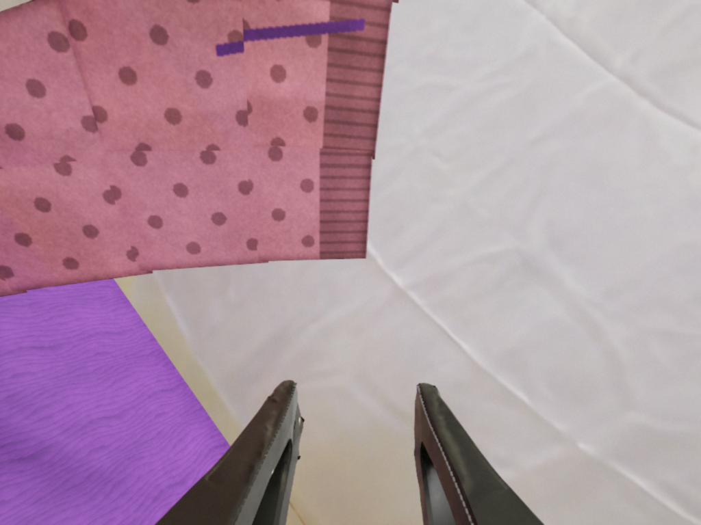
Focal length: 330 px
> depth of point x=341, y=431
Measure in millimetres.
Maybe 338 mm.
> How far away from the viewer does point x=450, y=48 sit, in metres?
Estimated at 0.295 m.
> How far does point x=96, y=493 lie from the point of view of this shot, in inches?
Around 9.6 in.
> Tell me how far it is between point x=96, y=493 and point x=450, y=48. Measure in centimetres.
45.6 cm
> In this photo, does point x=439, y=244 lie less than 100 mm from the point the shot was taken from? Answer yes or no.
no
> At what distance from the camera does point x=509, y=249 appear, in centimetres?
Somewhere near 28.0 cm.
